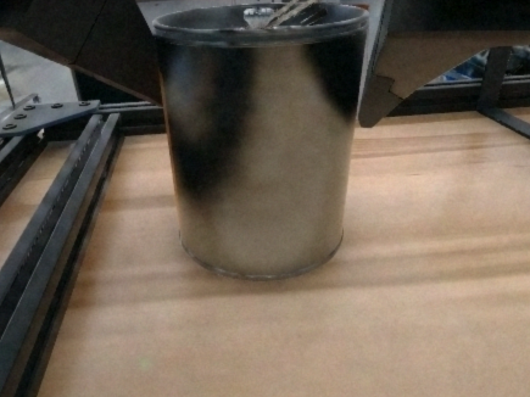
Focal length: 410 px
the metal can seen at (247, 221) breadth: 6.8 cm.
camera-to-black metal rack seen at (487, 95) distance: 30.8 cm.
